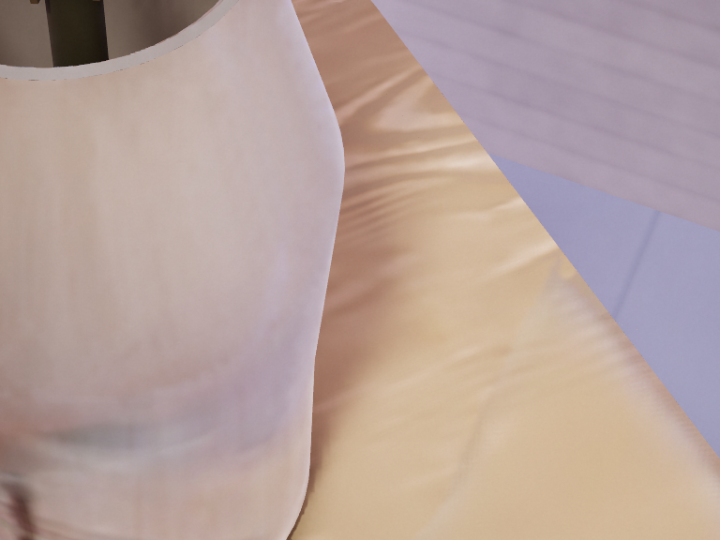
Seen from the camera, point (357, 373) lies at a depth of 534 mm.
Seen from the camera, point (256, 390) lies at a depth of 411 mm.
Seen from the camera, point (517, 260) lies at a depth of 560 mm.
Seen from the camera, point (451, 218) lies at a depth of 569 mm.
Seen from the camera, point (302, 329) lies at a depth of 413 mm.
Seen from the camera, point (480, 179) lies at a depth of 578 mm.
